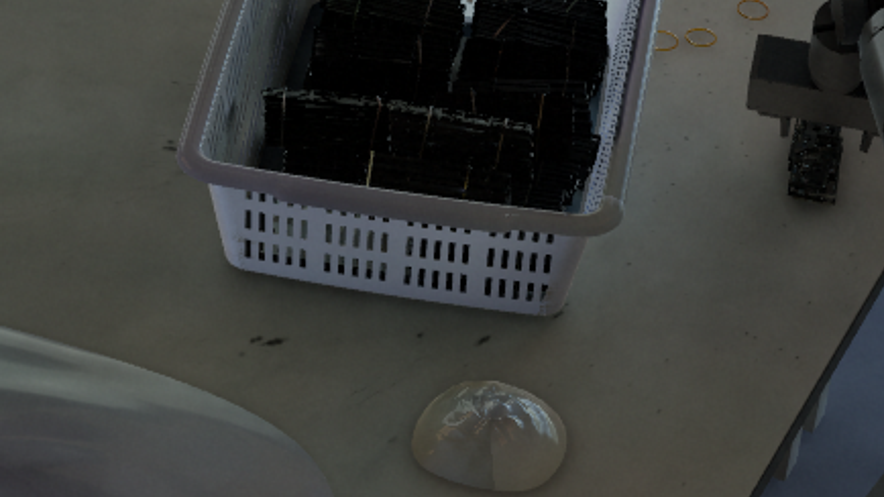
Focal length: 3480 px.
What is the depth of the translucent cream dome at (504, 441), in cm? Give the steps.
Physical size ≈ 12.2 cm
Endpoints: (421, 413), (561, 460)
Apparent size = √((561 - 421)² + (460 - 413)²) = 148 px
Depth = focal length × physical size / apparent size = 3480 × 12.2 / 148 = 286.9 cm
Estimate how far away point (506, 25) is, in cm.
320.9
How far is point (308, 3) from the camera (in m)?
3.292
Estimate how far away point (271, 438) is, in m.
2.822
